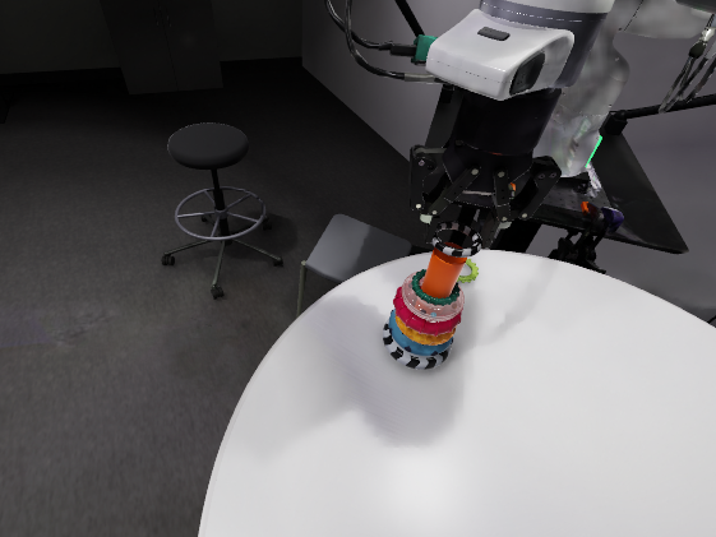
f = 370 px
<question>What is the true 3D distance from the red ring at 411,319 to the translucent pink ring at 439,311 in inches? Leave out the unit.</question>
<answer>1.5</answer>
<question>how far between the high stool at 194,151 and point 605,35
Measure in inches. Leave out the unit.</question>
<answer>57.4</answer>
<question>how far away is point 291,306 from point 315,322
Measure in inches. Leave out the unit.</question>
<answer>54.8</answer>
